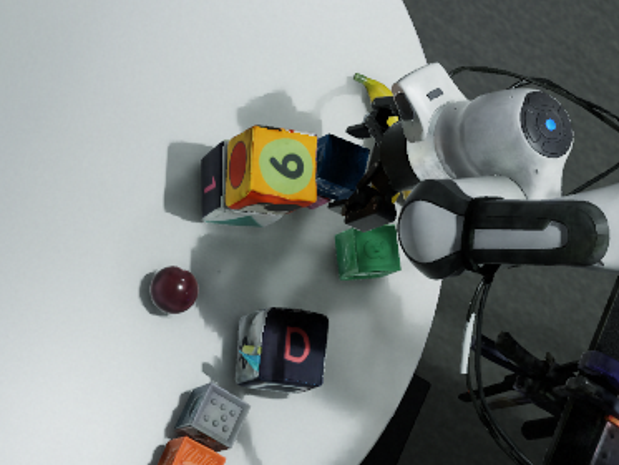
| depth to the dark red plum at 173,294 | 2.41 m |
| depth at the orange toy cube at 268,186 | 2.35 m |
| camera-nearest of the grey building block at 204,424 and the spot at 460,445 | the grey building block at 204,424 |
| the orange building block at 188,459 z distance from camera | 2.37 m |
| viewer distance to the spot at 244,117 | 2.53 m |
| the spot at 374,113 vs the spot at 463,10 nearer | the spot at 374,113 |
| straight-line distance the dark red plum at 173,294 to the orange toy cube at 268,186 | 0.17 m |
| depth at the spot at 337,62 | 2.60 m |
